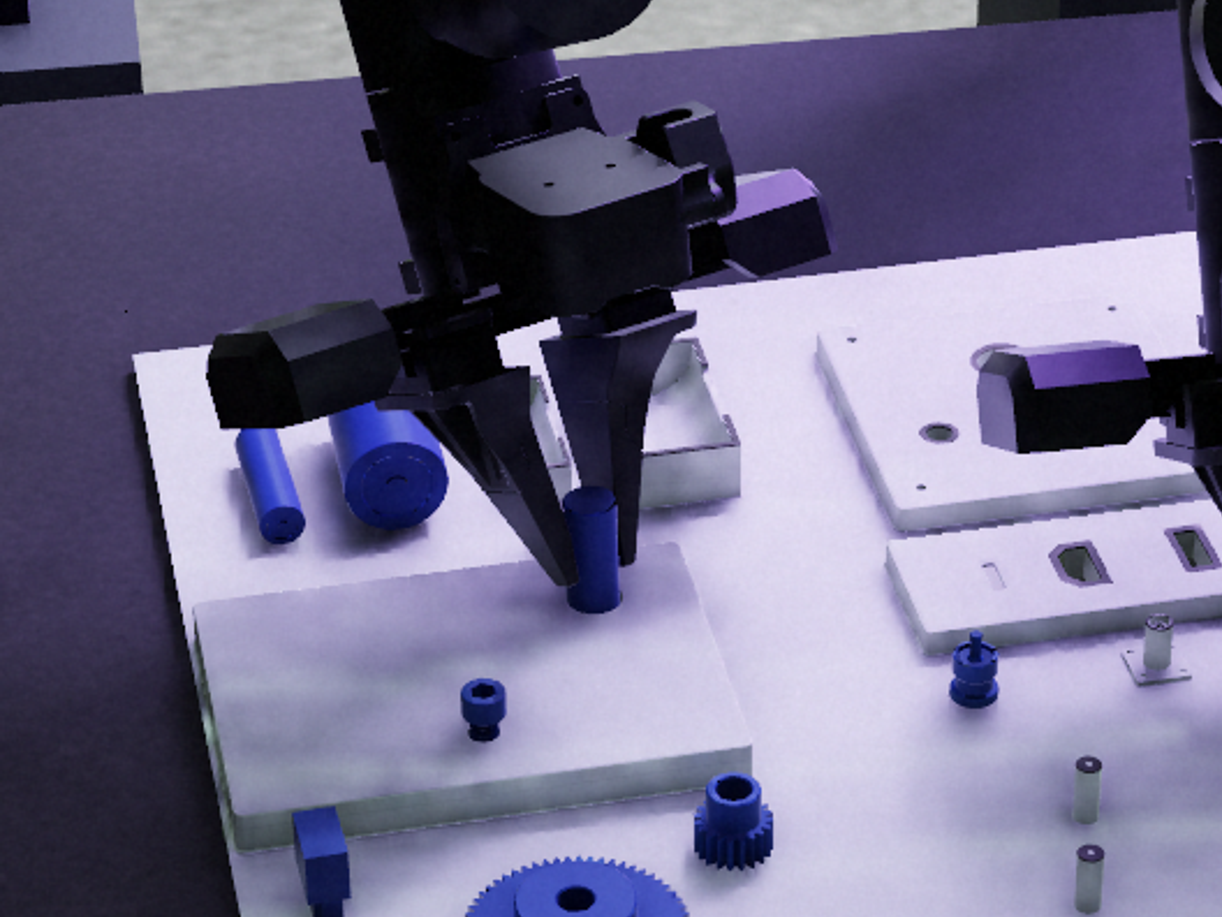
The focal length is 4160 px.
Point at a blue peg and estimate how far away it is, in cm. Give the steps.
Pixel: (593, 505)
Edges: (589, 486), (593, 613)
Apparent span = √((593 − 589)² + (613 − 486)²) = 127 px
Actual span ≈ 3.9 cm
Depth = focal length × actual span / apparent span = 4160 × 3.9 / 127 = 127.7 cm
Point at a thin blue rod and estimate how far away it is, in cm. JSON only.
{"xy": [276, 496], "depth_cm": 129.8}
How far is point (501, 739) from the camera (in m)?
1.194
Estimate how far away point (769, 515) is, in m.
1.315
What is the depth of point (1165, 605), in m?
1.262
